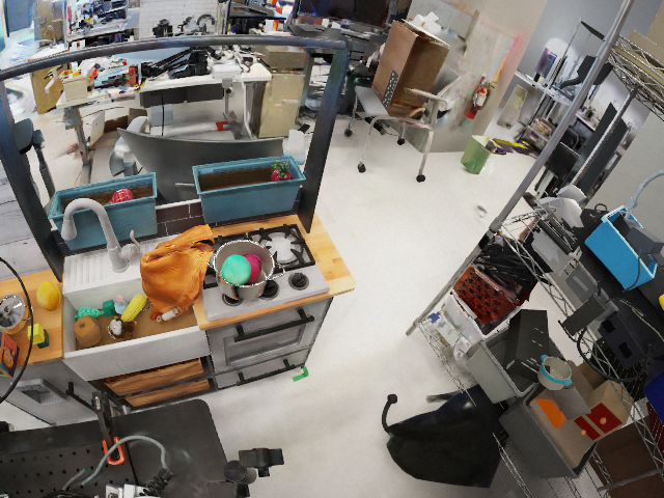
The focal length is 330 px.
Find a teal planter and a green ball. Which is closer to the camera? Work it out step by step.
Teal planter: pixel (260, 196), depth ≈ 78.0 cm
Green ball: pixel (240, 273), depth ≈ 62.7 cm
Depths: 62.7 < 78.0
Closer to the camera: green ball
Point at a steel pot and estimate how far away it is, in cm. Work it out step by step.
Pixel: (237, 249)
Edge pixels: (223, 244), (263, 292)
Size in the image = √((263 − 223)² + (292 − 244)²) = 62 px
Real size ≈ 13.5 cm
Depth = focal length × real size ÷ size in the image = 330 × 13.5 ÷ 62 = 71.9 cm
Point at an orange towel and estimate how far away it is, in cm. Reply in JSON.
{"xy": [174, 267], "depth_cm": 62.1}
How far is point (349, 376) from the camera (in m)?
1.24
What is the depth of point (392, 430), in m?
1.02
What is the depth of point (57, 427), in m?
0.33
